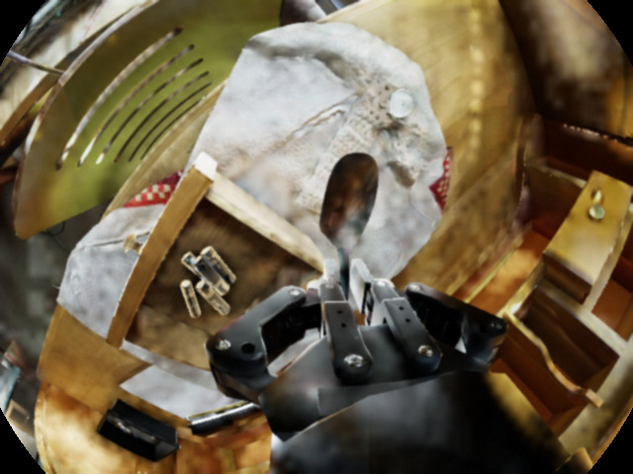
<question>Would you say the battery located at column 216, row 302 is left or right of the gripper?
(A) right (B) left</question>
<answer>B</answer>
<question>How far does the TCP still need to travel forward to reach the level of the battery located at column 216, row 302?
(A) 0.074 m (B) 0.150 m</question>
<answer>A</answer>
